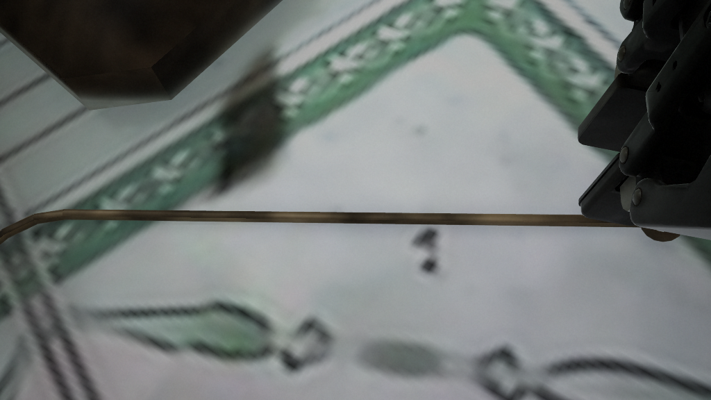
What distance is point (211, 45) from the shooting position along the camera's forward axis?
0.391 meters

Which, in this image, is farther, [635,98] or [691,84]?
[635,98]

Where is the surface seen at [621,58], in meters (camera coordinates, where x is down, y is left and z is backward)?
(-0.046, -0.087, -0.282)

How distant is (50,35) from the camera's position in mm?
383

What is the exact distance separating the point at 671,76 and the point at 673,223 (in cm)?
4.0

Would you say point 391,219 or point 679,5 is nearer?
point 679,5

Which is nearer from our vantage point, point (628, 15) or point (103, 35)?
point (628, 15)

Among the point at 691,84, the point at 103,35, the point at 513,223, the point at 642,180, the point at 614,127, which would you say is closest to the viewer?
the point at 691,84

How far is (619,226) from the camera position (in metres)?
0.339

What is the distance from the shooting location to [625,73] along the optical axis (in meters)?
0.285

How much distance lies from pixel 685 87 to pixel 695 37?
0.046ft

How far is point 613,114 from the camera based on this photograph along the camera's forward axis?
0.301 meters

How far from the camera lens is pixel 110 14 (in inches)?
14.57

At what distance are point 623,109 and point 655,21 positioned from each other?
0.158ft

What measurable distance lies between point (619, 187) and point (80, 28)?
233mm

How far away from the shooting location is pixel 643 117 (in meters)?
0.257

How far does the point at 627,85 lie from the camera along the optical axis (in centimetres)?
28.7

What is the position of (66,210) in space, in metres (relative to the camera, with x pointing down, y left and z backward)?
(0.005, 0.130, -0.389)

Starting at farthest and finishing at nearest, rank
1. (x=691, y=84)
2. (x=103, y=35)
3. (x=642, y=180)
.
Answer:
(x=103, y=35), (x=642, y=180), (x=691, y=84)

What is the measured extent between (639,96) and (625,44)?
0.019 metres

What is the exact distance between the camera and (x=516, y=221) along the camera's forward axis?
34.6 centimetres

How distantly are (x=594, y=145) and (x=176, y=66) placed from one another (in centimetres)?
18.3

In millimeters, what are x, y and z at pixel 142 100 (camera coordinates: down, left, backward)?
(-45, 96, -392)
